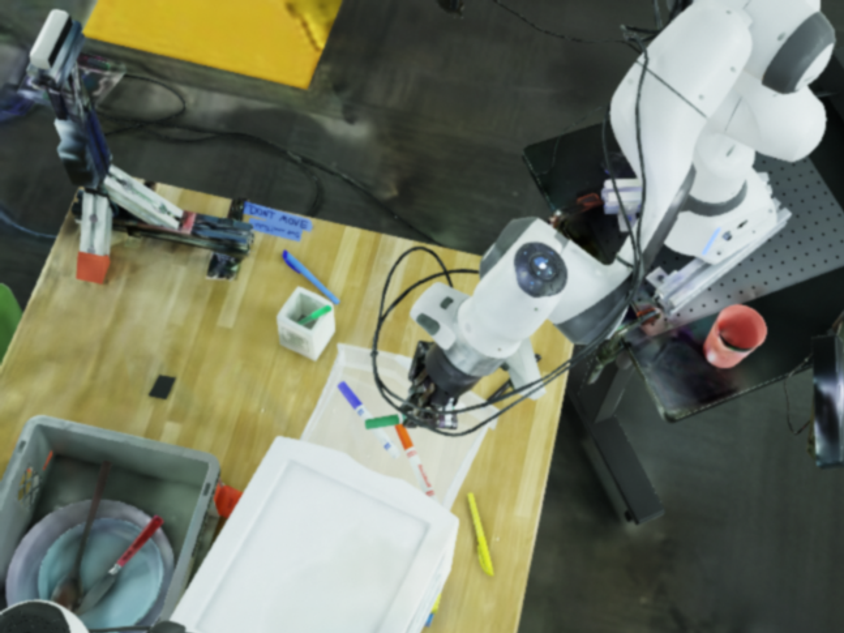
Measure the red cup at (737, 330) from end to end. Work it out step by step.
True size ≈ 11.7 cm
Opposite edges: (708, 360), (756, 312)
Apparent size = √((756 − 708)² + (360 − 312)²) = 68 px
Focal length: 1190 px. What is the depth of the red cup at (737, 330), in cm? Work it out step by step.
Depth = focal length × true size ÷ apparent size = 1190 × 11.7 ÷ 68 = 204.8 cm
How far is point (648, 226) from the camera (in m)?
1.424
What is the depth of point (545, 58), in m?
3.247
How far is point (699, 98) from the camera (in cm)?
136.2
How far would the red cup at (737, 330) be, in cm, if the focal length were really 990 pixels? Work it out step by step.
Depth = focal length × true size ÷ apparent size = 990 × 11.7 ÷ 68 = 170.3 cm
